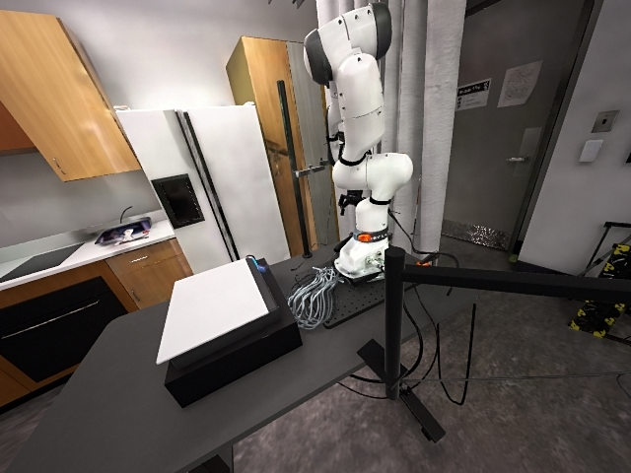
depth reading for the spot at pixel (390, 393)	18.5 inches
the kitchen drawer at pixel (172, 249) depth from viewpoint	63.0 inches
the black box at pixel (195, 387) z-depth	17.6 inches
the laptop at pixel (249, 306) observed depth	20.5 inches
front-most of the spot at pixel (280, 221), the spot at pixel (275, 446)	The spot at pixel (275, 446)
